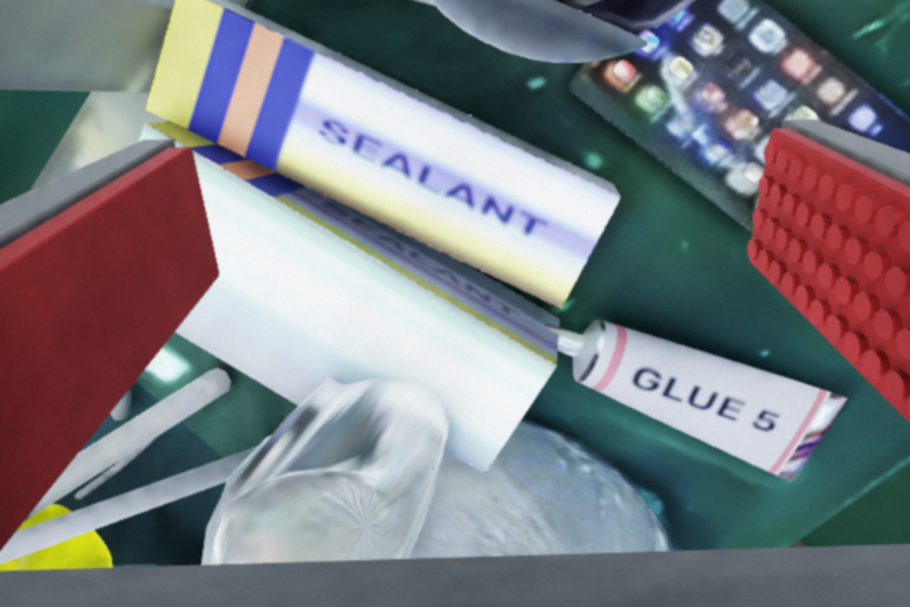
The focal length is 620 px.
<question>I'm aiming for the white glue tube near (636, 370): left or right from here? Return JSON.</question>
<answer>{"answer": "right"}</answer>
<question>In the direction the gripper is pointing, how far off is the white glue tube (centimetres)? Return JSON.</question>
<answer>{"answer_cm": 14.5}</answer>
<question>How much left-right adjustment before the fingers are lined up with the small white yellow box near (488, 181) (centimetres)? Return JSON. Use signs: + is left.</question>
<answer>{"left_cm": -0.9}</answer>
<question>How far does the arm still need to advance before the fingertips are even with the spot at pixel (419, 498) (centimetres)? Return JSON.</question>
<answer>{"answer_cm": 7.3}</answer>
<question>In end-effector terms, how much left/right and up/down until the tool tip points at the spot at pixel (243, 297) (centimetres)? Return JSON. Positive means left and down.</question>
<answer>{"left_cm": 10.5, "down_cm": 10.5}</answer>
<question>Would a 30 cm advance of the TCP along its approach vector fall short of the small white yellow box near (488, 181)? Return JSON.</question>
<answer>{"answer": false}</answer>
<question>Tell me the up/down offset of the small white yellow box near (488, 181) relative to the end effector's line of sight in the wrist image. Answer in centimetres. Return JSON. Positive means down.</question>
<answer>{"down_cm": 5.3}</answer>
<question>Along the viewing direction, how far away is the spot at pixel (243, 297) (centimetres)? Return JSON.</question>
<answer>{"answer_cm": 28.9}</answer>
